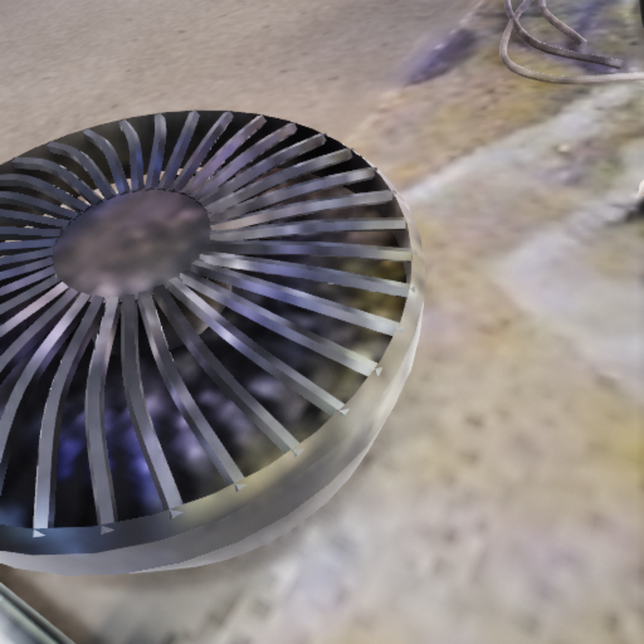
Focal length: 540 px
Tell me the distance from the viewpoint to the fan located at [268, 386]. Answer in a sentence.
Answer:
Its depth is about 176mm.
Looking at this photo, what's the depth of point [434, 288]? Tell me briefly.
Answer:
Somewhere near 269mm.
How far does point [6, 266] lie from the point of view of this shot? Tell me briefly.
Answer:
Roughly 187mm from the viewpoint.
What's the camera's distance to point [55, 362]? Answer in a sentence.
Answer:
Its depth is about 203mm.
